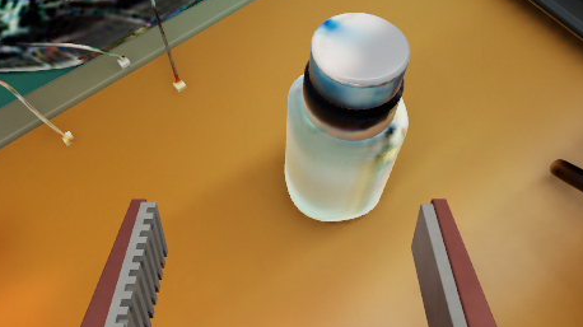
the white bottle at (345,140) camera depth ... 25.1 cm
pixel (213,71) z distance from camera ... 37.1 cm
pixel (508,78) distance from viewpoint ... 37.9 cm
d(pixel (115,78), the white bottle at (345,140)) ... 18.8 cm
pixel (470,215) distance from lens ... 32.4 cm
sensor-to-pixel (418,223) distance ... 14.3 cm
camera-to-pixel (387,155) distance ... 26.0 cm
